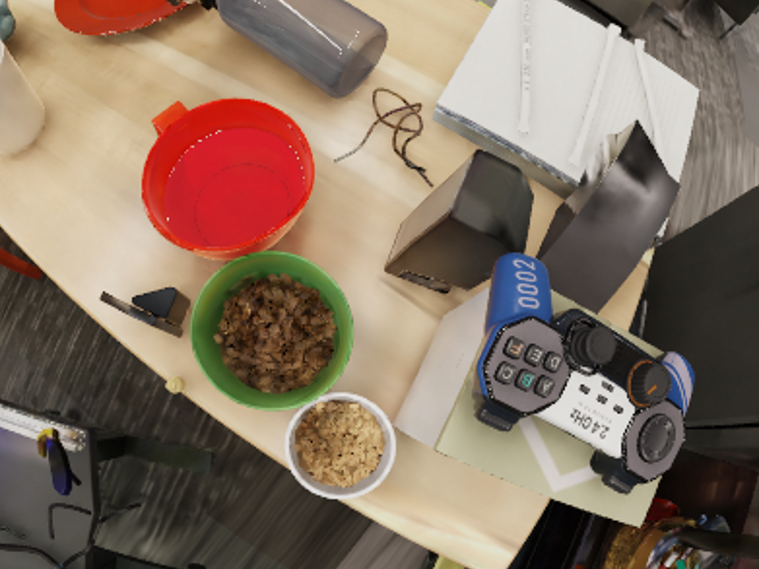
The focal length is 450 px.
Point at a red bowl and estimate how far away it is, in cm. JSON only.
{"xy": [231, 189], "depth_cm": 38.1}
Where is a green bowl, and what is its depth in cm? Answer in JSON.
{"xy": [296, 267], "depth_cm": 35.4}
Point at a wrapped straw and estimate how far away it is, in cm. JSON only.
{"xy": [525, 111], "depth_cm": 41.0}
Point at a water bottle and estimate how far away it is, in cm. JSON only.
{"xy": [294, 10], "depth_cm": 38.8}
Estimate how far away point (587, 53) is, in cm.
42.3
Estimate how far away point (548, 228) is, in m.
0.42
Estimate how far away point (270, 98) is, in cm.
46.0
